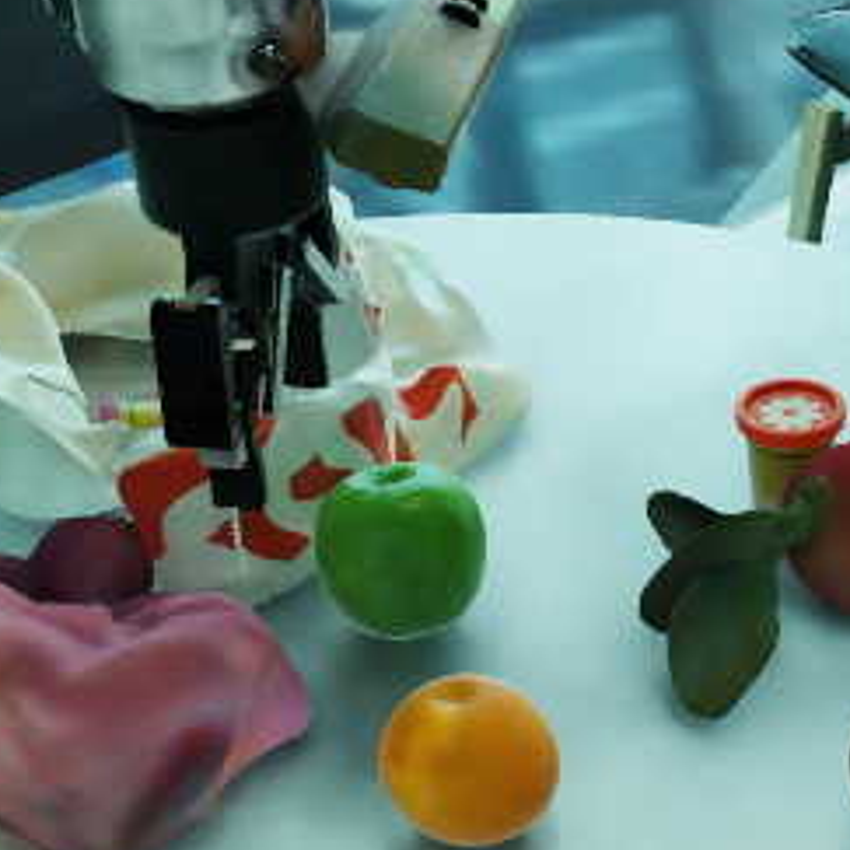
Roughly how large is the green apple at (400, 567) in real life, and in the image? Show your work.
Actual size ~ 8.2 cm
Edges: (400, 461), (400, 640)
Apparent size = 640 - 461 = 179 px
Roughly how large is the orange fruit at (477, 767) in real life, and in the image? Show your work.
Actual size ~ 7.0 cm
Edges: (406, 696), (531, 821)
Apparent size = sqrt((531 - 406)**2 + (821 - 696)**2) = 177 px
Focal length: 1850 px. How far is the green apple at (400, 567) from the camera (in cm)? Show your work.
Depth = focal length * actual size / apparent size = 1850 * 8.2 / 179 = 84.7 cm
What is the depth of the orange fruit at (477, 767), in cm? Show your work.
Depth = focal length * actual size / apparent size = 1850 * 7.0 / 177 = 73.2 cm
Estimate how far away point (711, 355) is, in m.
1.03
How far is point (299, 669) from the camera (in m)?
0.86
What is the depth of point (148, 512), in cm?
85.4
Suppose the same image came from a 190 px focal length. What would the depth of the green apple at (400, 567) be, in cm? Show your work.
Depth = focal length * actual size / apparent size = 190 * 8.2 / 179 = 8.7 cm
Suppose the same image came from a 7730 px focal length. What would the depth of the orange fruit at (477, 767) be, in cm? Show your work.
Depth = focal length * actual size / apparent size = 7730 * 7.0 / 177 = 305.7 cm
